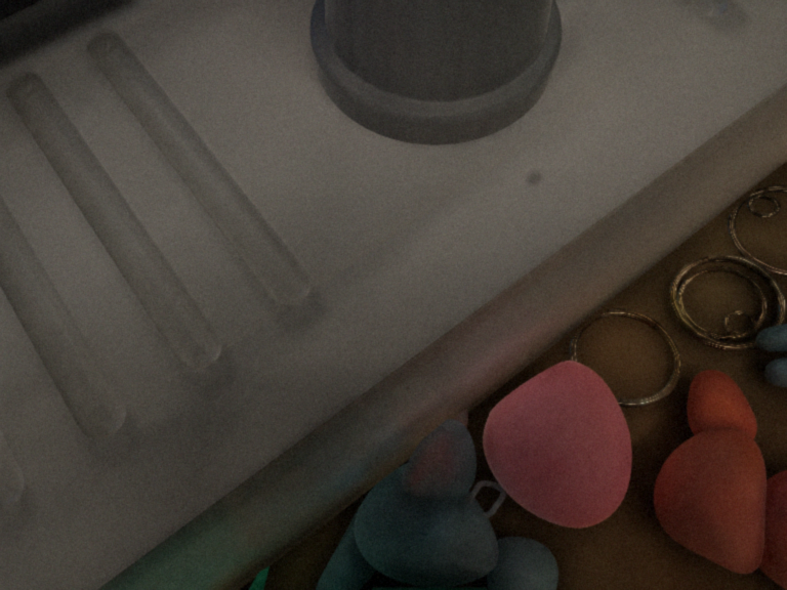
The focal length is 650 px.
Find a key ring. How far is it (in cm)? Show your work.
Location: (711, 338)
Edge pixels: (688, 263), (756, 330)
Apparent size = sqrt((756 - 688)**2 + (330 - 263)**2) = 95 px
True size ~ 3.0 cm
Depth = focal length * true size / apparent size = 650 * 3.0 / 95 = 20.5 cm
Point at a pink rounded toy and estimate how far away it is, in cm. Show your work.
Location: (565, 473)
Edge pixels: (520, 385), (608, 517)
Apparent size = sqrt((608 - 520)**2 + (517 - 385)**2) = 159 px
True size ~ 3.9 cm
Depth = focal length * true size / apparent size = 650 * 3.9 / 159 = 15.9 cm
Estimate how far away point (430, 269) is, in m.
0.115
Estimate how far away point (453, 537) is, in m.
0.164
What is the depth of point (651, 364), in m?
0.211
